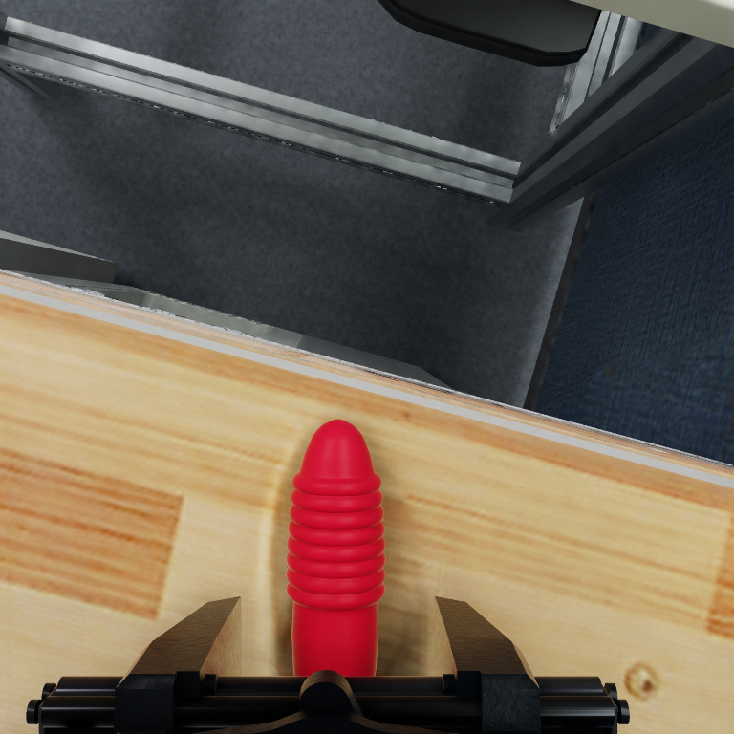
- Which of the two, pixel (665, 202) or pixel (688, 391), is further from the camera?
- pixel (665, 202)
- how far pixel (146, 189) from pixel (414, 500)
- around 80.2 centimetres
- How much more remote from the camera is pixel (146, 189) than pixel (618, 464)?
- around 72.7 centimetres
- Where along the depth axis is pixel (209, 364), counting from the camera?
- around 21.1 centimetres
- Which is farther from the spot the photo was taken from, pixel (468, 313) or pixel (414, 500)?
- pixel (468, 313)
- Kindly provide the distance between pixel (665, 202) and pixel (468, 313).
- around 40.1 centimetres
